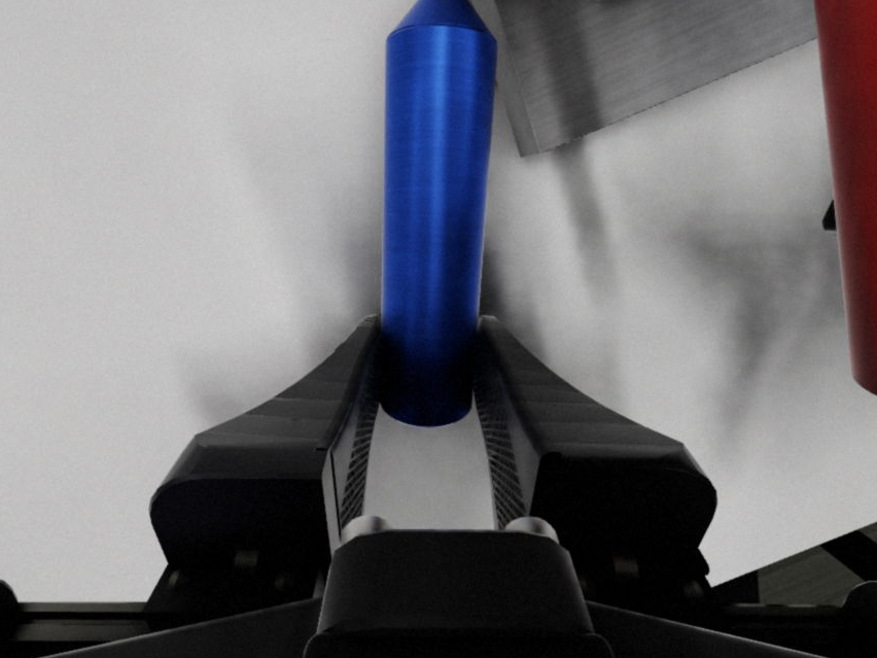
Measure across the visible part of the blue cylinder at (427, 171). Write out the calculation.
Real size ≈ 2.7 cm
Opposite edges: (382, 171), (488, 173)
Size in pixels = √((488 - 382)² + (173 - 171)²) = 106 px
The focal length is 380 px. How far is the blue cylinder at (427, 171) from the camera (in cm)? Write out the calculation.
Depth = focal length · real size / size in pixels = 380 · 2.7 / 106 = 9.7 cm
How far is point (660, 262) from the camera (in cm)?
13.7
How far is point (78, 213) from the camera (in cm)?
10.7
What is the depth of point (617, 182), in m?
0.128
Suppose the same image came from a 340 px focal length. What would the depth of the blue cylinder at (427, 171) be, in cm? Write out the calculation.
Depth = focal length · real size / size in pixels = 340 · 2.7 / 106 = 8.7 cm
